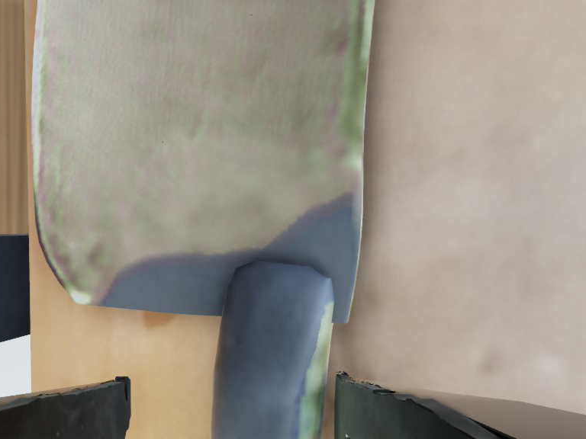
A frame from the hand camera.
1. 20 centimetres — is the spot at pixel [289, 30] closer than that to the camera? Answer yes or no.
Yes
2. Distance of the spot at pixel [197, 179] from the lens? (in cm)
It's 9.9 centimetres away.
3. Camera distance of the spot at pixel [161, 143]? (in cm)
Somewhere near 10.3 centimetres.
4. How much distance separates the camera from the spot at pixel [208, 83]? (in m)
0.099 metres, roughly.
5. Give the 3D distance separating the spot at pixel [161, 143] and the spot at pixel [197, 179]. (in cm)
Somewhere around 1.5 centimetres.
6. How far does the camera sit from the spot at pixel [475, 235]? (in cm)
I'd estimate 8.8 centimetres.
